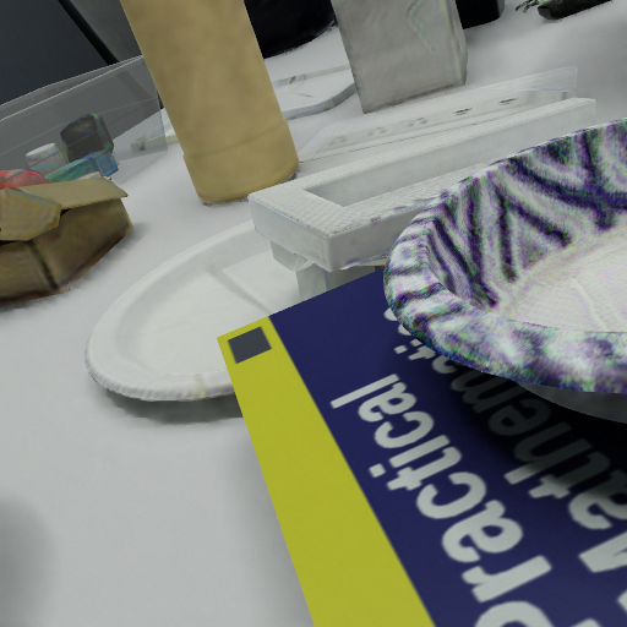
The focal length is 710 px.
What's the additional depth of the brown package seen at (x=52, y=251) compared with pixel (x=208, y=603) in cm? 30.6cm farther.
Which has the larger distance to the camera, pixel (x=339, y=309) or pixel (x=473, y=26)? Pixel (x=473, y=26) is further.
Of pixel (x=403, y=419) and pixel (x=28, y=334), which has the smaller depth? It's pixel (x=403, y=419).
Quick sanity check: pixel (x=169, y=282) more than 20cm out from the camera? yep
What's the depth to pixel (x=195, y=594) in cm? Estimated at 22.4cm.
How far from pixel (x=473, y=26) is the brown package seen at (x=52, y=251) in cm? My estimate is 71.8cm.
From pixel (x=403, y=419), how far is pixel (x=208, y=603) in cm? Close to 8.7cm.
